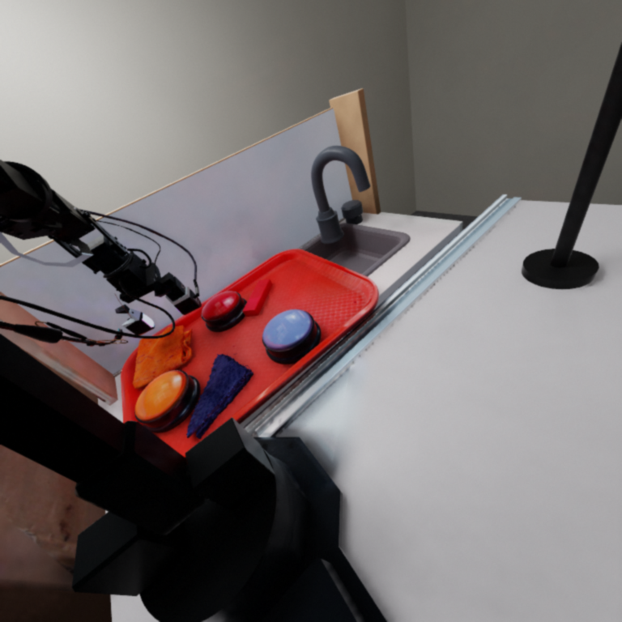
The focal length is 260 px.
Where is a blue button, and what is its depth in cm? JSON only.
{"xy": [284, 346], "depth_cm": 32.5}
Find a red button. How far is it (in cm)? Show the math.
Position in the image: (226, 305)
Opposite edges: (207, 328), (240, 295)
Size in pixels = sqrt((240 - 207)**2 + (328 - 295)**2) = 47 px
True size ~ 7.9 cm
Distance from the camera = focal length * true size / size in pixels = 260 * 7.9 / 47 = 43.7 cm
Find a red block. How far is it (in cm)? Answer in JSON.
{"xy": [253, 302], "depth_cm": 44.8}
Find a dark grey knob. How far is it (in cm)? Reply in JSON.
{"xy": [356, 208], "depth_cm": 58.5}
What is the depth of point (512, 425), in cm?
22.6
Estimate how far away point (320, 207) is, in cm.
55.0
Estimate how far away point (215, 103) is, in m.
1.068
